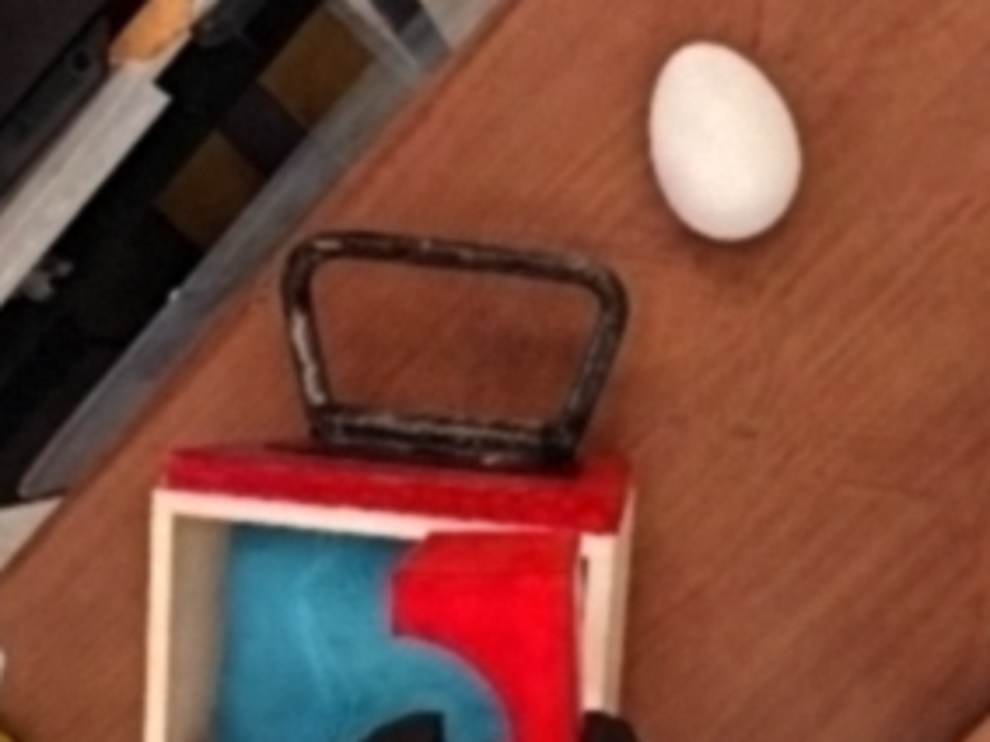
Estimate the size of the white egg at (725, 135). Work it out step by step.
True size ~ 5.2 cm
Edge pixels: (725, 49), (725, 238)
Apparent size = 238 - 49 = 189 px
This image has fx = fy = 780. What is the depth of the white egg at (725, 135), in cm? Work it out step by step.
Depth = focal length * true size / apparent size = 780 * 5.2 / 189 = 21.5 cm
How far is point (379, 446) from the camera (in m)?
0.22
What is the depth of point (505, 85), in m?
0.26
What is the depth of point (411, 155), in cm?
26.2
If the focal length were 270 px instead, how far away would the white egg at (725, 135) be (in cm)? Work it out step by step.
Depth = focal length * true size / apparent size = 270 * 5.2 / 189 = 7.4 cm
